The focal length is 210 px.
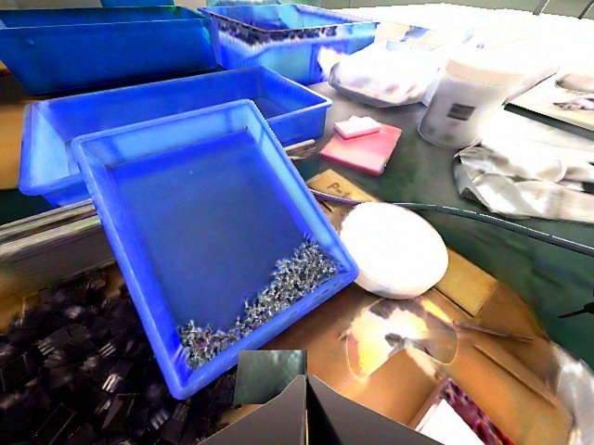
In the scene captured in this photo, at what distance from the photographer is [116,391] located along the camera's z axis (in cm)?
14.3

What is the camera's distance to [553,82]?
62.1 centimetres

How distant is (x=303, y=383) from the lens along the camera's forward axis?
0.072m

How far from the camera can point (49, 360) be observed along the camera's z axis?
5.75 inches

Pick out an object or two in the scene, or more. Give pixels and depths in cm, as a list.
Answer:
- round white lid [403, 245]: 21.4 cm
- dark blue crate [137, 38]: 50.1 cm
- white plastic jar [475, 106]: 33.2 cm
- blue bin [190, 214]: 20.3 cm

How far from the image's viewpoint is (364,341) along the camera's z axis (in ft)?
0.587

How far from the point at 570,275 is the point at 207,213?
0.391 meters

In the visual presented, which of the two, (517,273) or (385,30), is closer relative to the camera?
(517,273)

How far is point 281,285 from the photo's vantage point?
200 millimetres

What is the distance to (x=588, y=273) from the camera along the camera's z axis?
0.235 metres

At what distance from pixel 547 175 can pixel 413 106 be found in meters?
0.295

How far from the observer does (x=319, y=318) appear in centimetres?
19.1

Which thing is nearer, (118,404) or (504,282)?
(118,404)

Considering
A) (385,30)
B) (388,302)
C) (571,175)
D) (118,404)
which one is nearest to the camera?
(118,404)

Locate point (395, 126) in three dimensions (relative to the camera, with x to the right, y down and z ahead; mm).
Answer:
(203, -198, 439)

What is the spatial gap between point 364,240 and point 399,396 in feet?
0.410

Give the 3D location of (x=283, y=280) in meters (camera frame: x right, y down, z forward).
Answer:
(-0.013, 0.055, 0.202)

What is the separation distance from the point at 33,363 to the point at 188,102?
1.417 feet
